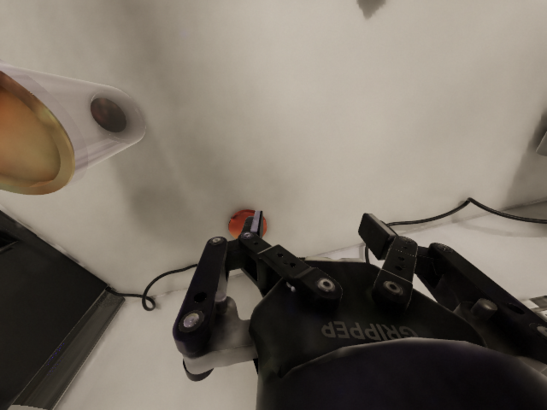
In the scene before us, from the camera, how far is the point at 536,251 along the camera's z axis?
29.6 cm

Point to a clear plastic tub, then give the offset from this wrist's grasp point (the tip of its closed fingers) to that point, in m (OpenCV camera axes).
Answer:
[85,110], offset (-0.201, -0.094, -0.013)

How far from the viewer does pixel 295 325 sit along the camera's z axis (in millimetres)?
61

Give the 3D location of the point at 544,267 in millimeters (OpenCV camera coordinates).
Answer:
(432, 100, 275)

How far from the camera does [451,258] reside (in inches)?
3.72

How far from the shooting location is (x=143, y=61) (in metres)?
0.211

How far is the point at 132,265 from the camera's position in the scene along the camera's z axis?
39.1 cm

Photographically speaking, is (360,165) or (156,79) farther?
(360,165)

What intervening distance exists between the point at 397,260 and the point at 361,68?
10.23 inches

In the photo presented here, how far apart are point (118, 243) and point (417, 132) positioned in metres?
0.590

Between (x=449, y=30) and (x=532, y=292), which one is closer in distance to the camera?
(x=449, y=30)

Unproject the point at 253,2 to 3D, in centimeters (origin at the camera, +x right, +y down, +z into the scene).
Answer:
(-2.2, -22.4, 19.2)

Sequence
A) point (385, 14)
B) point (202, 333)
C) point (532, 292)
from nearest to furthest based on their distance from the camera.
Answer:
point (202, 333) → point (385, 14) → point (532, 292)

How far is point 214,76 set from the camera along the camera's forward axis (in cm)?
22.3

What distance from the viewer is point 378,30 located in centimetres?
21.0

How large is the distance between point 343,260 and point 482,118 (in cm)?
38.2

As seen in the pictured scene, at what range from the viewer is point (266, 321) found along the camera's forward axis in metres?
0.062

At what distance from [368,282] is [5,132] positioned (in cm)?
27.1
